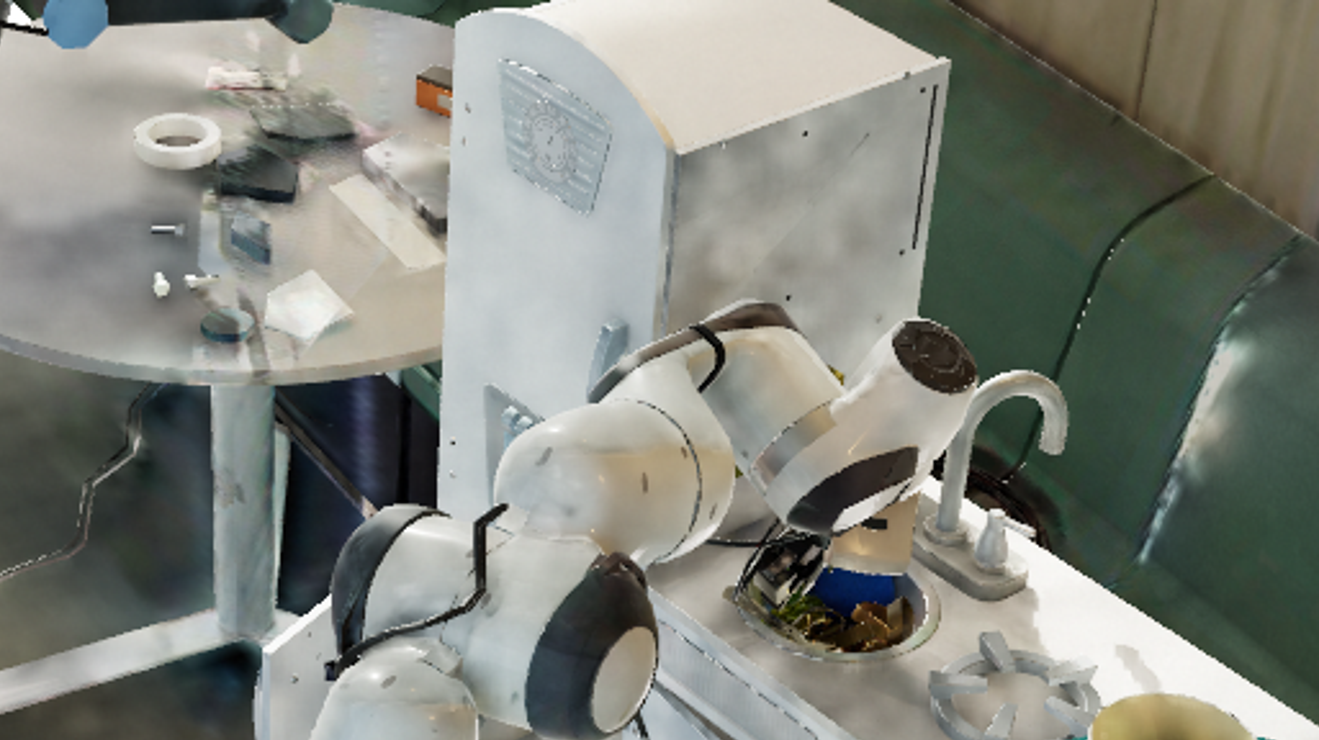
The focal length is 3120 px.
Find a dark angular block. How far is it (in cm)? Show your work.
Pixel: (237, 165)
Opposite edges: (216, 166), (300, 179)
Apparent span = sqrt((300 - 216)^2 + (179 - 166)^2) = 85 px
True span: about 10.8 cm
Depth = focal length * true span / apparent span = 3120 * 10.8 / 85 = 396.4 cm
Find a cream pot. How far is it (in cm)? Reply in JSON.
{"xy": [1119, 720], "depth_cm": 227.7}
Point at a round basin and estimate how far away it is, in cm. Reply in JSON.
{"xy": [926, 597], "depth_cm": 250.1}
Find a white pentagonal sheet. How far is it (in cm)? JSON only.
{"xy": [296, 301], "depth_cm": 368.1}
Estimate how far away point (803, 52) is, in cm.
246.0
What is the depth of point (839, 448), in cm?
220.9
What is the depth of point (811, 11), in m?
2.525
